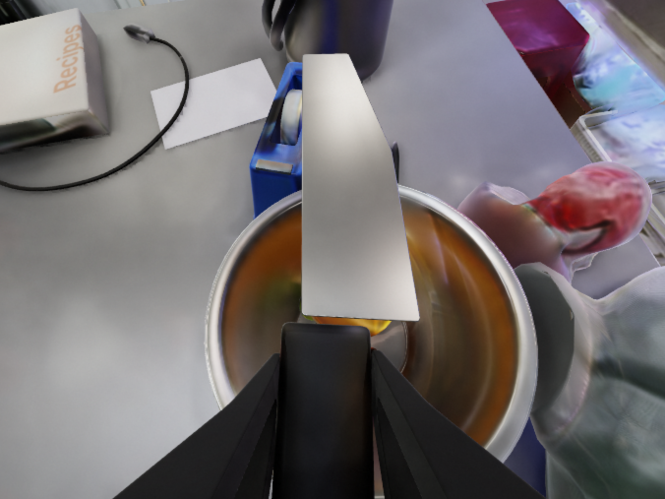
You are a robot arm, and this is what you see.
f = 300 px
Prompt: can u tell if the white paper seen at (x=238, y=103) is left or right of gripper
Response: From what I can see, left.

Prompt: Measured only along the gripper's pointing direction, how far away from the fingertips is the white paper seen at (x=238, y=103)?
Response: Something like 13.0 in.

